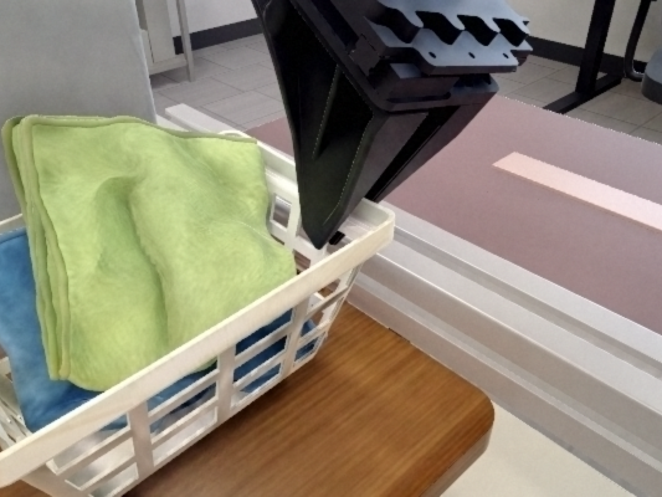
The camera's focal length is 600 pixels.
How far back from pixel column 88, row 107 is pixel column 501, row 254 along the optical axis? In cm, please. -> roughly 29.6 cm
Depth reading at the white basket near column 108, row 456? In cm, please. -> roughly 21.4 cm
Work out which of pixel column 353, row 203 and pixel column 404, row 71 is closer to the camera. -> pixel column 404, row 71
From where this photo was taken, how far away is pixel column 297, row 203? In cm, please. -> roughly 24.4 cm
What's the depth of pixel column 537, row 141 in this frame? In cm, please. -> roughly 75.7 cm
